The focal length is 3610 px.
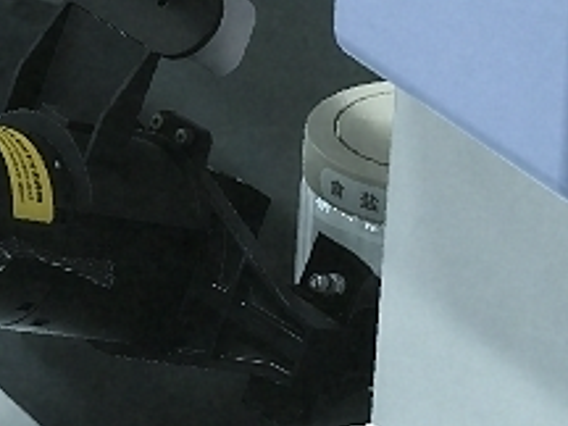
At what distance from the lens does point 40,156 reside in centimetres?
102.7

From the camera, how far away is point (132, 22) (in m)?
1.03

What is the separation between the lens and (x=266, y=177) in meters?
1.29

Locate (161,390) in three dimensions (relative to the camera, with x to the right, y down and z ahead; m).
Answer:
(-0.039, 0.056, 1.150)

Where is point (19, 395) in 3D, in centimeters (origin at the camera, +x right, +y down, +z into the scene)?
(-8.3, 5.8, 114.2)

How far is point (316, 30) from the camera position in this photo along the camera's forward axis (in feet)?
4.62

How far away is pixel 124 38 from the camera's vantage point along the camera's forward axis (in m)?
1.04

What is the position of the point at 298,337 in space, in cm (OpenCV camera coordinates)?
(0.4, 3.6, 103.1)

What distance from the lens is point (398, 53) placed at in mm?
749

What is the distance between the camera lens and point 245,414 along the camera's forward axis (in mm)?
1139

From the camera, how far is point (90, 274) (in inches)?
40.20

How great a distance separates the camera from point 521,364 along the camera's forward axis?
0.77 metres
